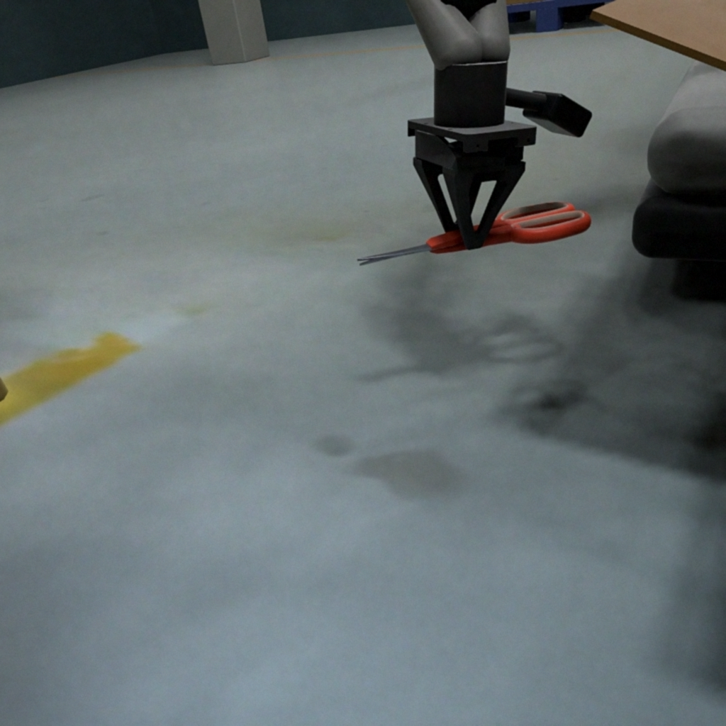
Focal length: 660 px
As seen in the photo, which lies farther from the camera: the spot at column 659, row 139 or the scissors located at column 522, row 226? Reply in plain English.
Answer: Of the two, the spot at column 659, row 139 and the scissors located at column 522, row 226, the farther is the spot at column 659, row 139.
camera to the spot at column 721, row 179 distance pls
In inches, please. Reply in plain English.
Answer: The z-distance from the camera to the spot at column 721, row 179 is 25.8 inches.
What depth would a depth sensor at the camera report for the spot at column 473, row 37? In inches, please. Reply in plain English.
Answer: Along the camera's viewing axis, the spot at column 473, row 37 is 19.3 inches out.
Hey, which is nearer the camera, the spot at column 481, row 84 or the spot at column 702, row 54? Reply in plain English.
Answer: Of the spot at column 481, row 84 and the spot at column 702, row 54, the camera is closer to the spot at column 702, row 54.
